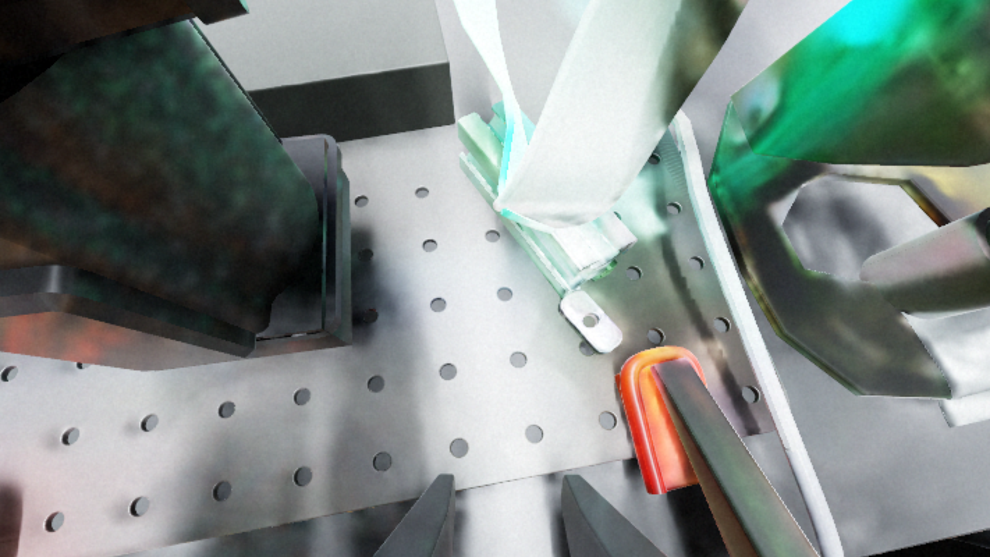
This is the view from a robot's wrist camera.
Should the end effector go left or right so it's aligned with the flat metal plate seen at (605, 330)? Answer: right
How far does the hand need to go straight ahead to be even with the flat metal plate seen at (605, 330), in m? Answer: roughly 0.043 m
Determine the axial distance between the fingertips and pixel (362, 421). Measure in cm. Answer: roughly 2.8 cm
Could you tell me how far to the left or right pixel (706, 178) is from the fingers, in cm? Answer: 9.9 cm right
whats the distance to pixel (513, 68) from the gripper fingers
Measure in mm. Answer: roughly 180 mm
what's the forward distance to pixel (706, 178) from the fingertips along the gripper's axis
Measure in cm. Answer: roughly 10.7 cm
